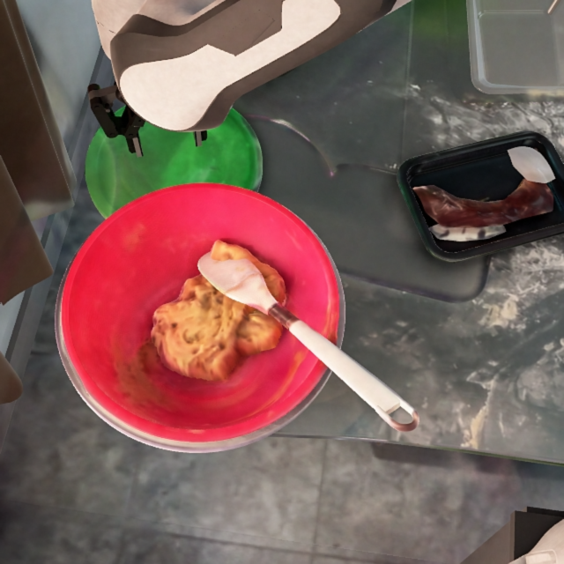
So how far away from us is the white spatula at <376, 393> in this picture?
about 0.741 m

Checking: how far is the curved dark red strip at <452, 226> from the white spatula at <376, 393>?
about 0.301 m

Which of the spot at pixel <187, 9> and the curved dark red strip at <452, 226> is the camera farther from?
the curved dark red strip at <452, 226>

